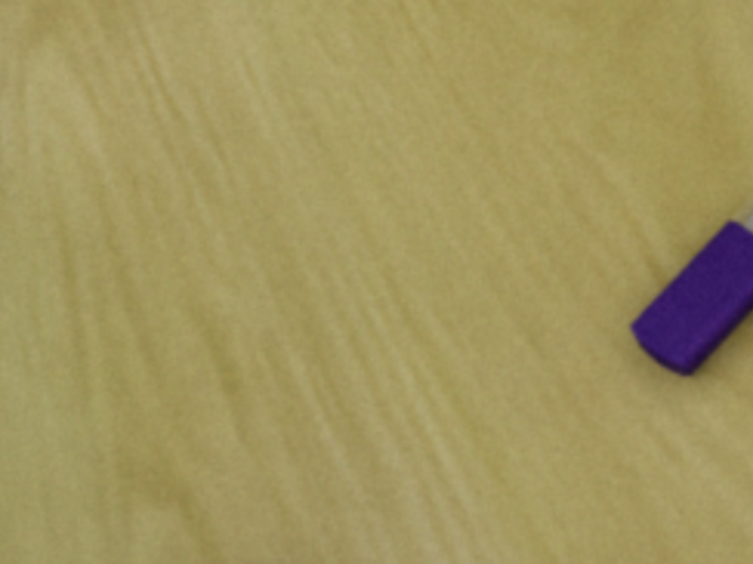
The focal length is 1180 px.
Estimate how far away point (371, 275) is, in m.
0.34
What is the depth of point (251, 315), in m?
0.35
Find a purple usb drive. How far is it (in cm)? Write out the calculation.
Pixel: (689, 331)
Opposite edges: (681, 271), (740, 326)
Span in the image = sqrt((740 - 681)^2 + (326 - 271)^2) = 81 px
Physical span ≈ 2.0 cm
Distance from the camera = focal length * physical span / span in the image = 1180 * 2.0 / 81 = 29.1 cm
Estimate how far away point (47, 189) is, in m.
0.41
